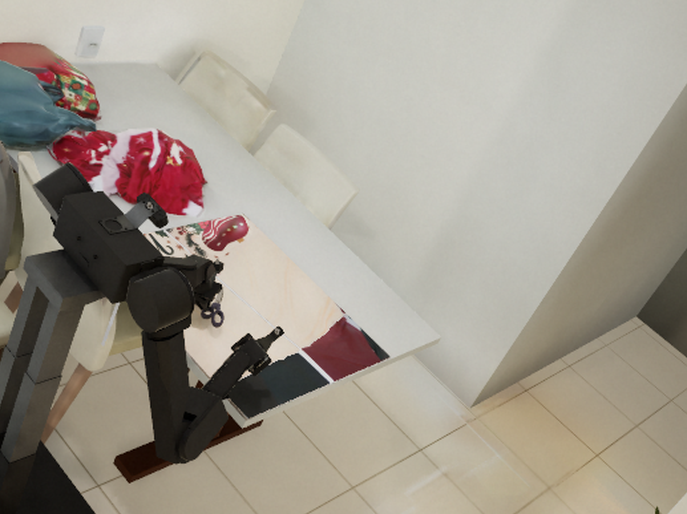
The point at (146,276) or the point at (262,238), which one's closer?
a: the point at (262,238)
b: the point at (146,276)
b

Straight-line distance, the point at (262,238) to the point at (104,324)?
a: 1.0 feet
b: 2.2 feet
b

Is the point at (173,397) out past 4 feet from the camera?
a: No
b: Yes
b

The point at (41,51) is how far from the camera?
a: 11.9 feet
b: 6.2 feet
a

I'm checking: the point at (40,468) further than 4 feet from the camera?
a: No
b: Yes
b

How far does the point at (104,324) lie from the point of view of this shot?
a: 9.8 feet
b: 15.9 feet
a

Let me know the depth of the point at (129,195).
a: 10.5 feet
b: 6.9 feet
a

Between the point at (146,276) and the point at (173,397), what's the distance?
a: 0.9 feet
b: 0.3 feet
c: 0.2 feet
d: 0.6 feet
a

